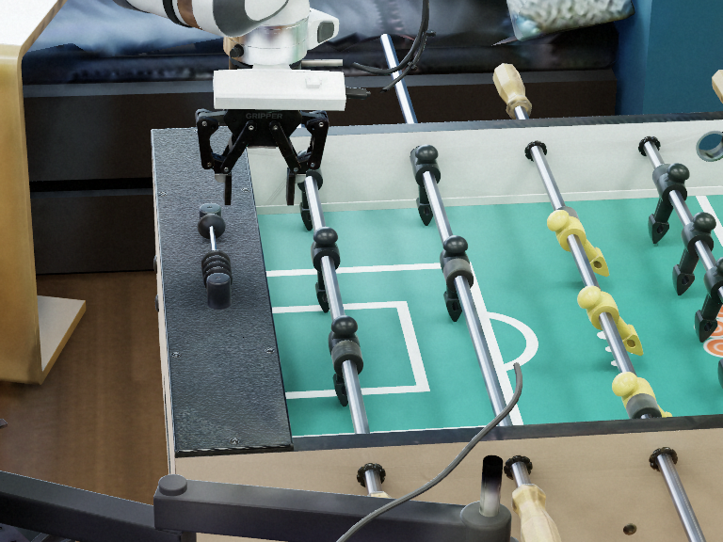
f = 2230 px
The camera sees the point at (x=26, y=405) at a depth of 384 centimetres.
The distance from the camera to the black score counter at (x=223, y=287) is 242 centimetres.
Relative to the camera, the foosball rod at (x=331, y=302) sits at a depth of 251 centimetres.
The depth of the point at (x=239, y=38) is 228 centimetres.
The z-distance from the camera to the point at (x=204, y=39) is 405 centimetres.
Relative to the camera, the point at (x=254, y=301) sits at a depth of 244 centimetres.
